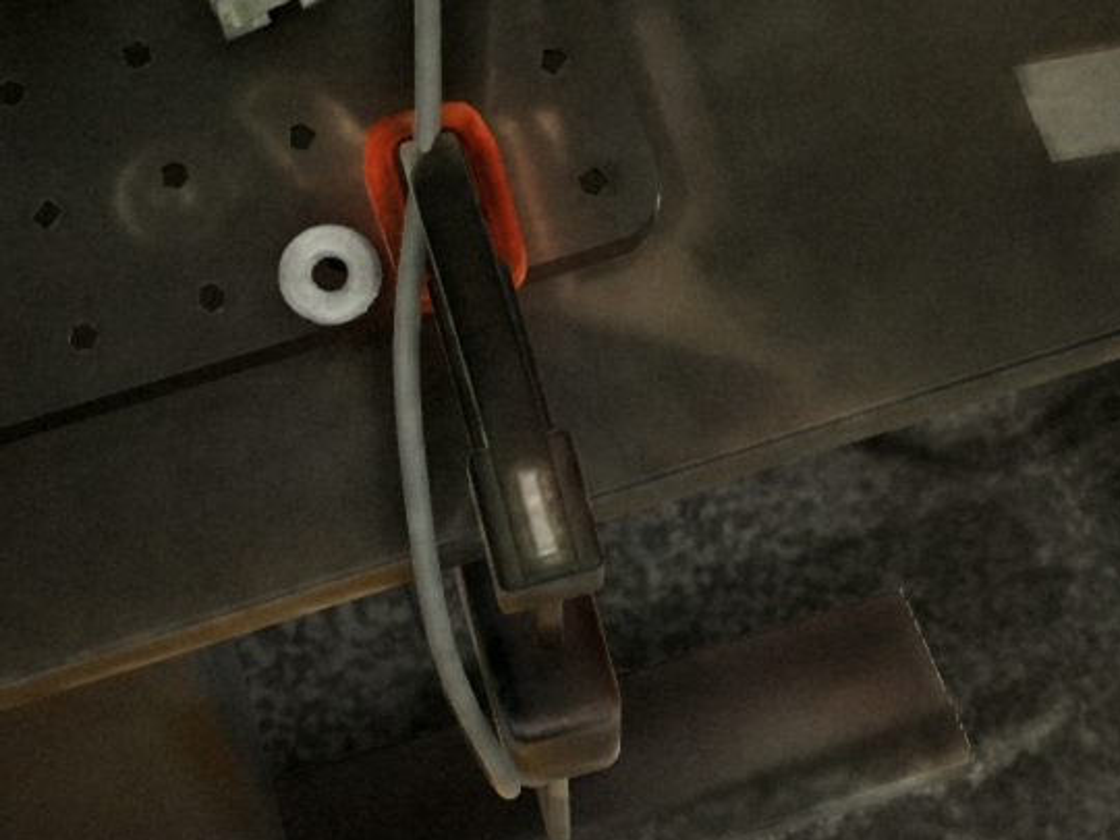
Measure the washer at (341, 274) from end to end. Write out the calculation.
Real size: about 2.0 cm
Opposite edges: (277, 274), (381, 274)
Apparent size = 381 - 277 = 104 px
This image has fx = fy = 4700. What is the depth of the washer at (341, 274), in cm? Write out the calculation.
Depth = focal length * real size / apparent size = 4700 * 2.0 / 104 = 90.4 cm
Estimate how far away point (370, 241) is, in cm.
89.7
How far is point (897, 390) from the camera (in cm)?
90.5
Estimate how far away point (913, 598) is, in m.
1.752
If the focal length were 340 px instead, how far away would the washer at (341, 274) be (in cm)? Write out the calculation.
Depth = focal length * real size / apparent size = 340 * 2.0 / 104 = 6.5 cm
